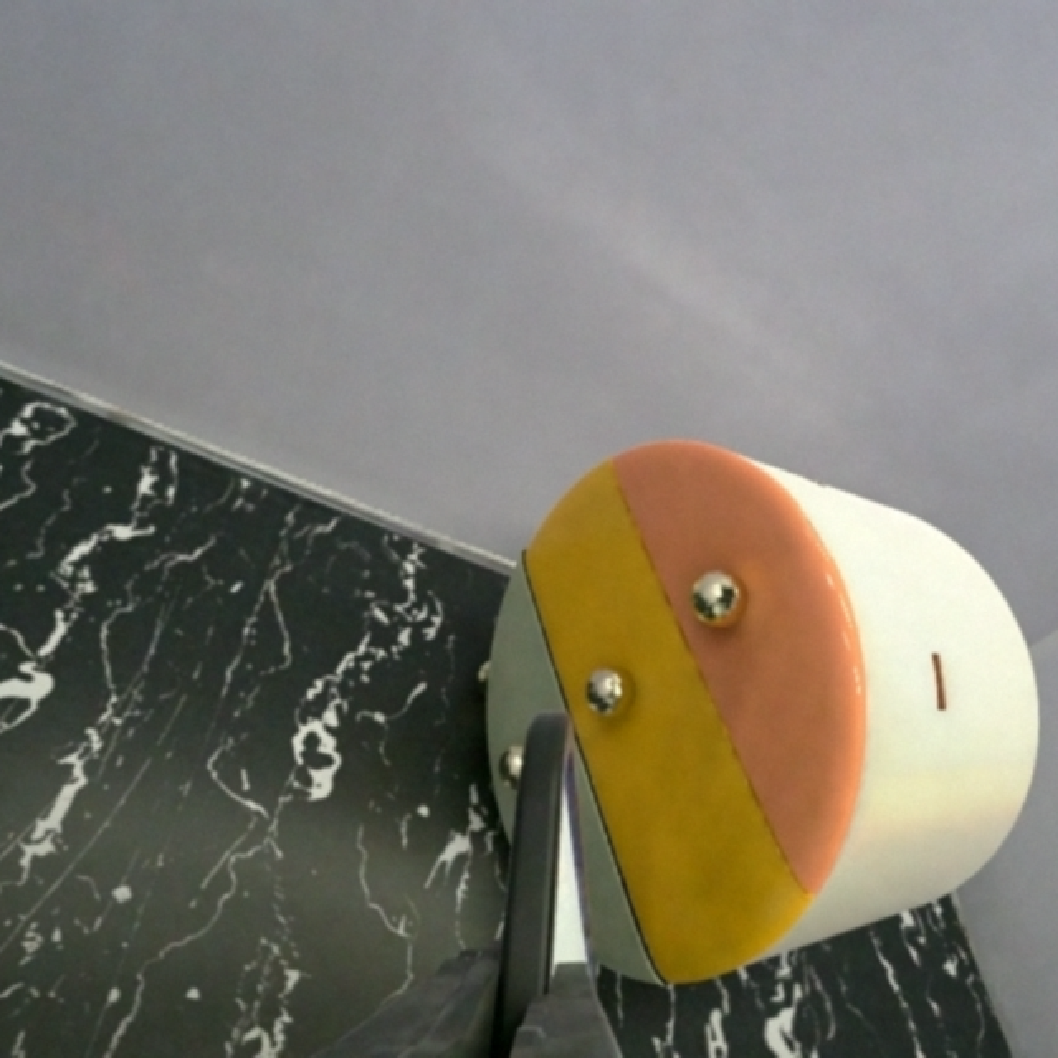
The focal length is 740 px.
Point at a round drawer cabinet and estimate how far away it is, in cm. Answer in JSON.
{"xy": [797, 643], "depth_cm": 27.9}
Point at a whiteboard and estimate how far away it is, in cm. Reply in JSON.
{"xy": [548, 820], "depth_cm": 9.3}
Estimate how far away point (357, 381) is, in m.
0.47
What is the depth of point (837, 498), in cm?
34.7
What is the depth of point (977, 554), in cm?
63.9
